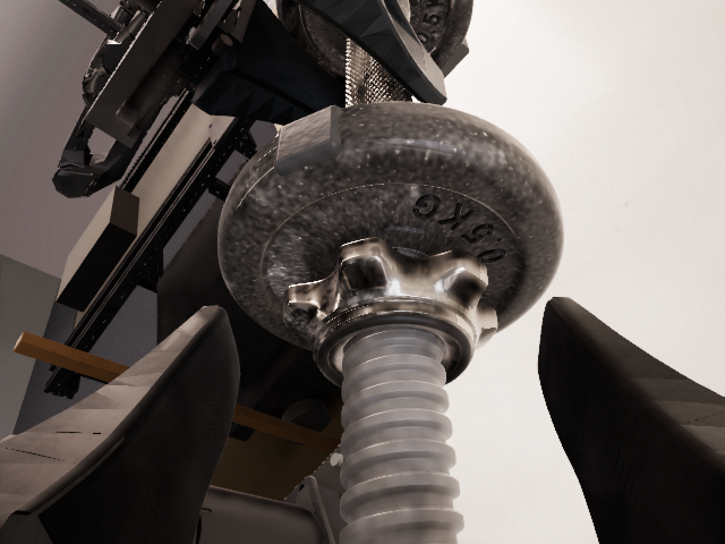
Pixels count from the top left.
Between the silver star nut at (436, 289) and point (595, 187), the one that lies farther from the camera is point (595, 187).
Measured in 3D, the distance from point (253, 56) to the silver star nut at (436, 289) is 11.0 cm.
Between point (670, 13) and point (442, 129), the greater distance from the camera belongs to point (670, 13).
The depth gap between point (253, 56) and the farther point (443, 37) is 7.8 cm.
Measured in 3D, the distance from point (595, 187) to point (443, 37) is 14.8 cm.
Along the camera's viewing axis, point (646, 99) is 33.5 cm out.
